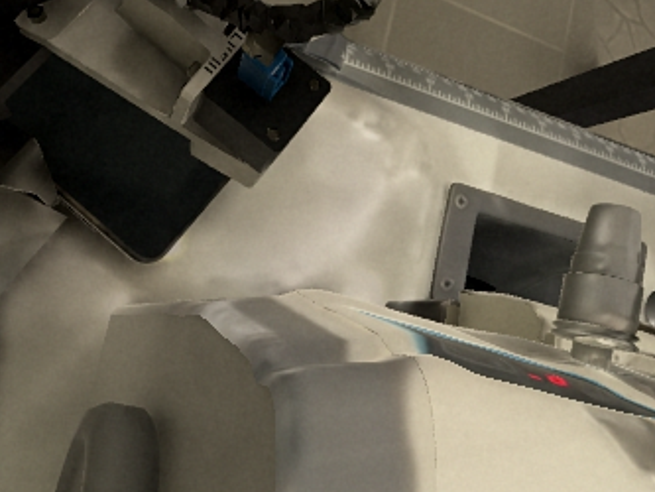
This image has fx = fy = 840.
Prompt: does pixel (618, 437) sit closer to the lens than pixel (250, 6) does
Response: Yes.

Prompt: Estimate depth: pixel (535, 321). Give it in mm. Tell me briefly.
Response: The range from the camera to pixel (535, 321) is 327 millimeters.

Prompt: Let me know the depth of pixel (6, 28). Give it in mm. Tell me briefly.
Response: The camera depth at pixel (6, 28) is 261 millimeters.

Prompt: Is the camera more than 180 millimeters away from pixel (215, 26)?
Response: Yes.

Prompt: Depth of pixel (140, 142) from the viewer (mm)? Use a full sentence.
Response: As far as I can tell, pixel (140, 142) is 367 millimeters from the camera.

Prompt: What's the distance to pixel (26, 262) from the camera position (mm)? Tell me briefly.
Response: Measured from the camera, pixel (26, 262) is 353 millimeters away.

